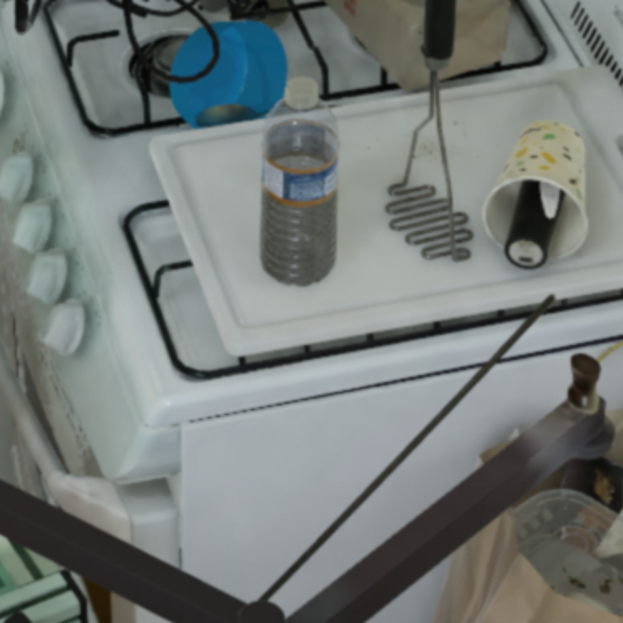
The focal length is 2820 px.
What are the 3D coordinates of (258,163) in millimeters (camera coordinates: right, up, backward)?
(-47, 132, -2512)

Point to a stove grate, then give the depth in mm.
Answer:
(161, 270), 2434 mm

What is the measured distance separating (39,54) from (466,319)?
524 mm

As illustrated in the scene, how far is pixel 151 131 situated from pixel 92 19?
20.4 centimetres

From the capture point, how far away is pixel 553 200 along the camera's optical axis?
2.404 m

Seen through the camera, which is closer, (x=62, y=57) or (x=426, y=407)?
(x=426, y=407)

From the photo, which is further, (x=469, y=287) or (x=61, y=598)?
(x=469, y=287)

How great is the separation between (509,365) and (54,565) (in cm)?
44.2

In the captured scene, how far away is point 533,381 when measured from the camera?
2.454m

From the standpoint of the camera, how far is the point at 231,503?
2446mm

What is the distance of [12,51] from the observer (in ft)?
8.981

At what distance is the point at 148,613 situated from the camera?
2525 millimetres

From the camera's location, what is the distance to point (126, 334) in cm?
242.5

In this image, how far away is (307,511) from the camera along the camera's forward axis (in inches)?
97.69

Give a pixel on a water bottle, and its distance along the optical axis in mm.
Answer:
(285, 252), 2358 mm

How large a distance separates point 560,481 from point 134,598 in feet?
2.971

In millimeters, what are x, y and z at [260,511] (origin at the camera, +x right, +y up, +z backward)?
(-44, -174, -2464)

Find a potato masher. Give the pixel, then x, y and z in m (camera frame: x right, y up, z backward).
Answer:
[441,24], at (0.106, 0.234, -2.292)

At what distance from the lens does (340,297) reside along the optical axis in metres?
2.383

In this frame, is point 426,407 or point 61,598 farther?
point 426,407
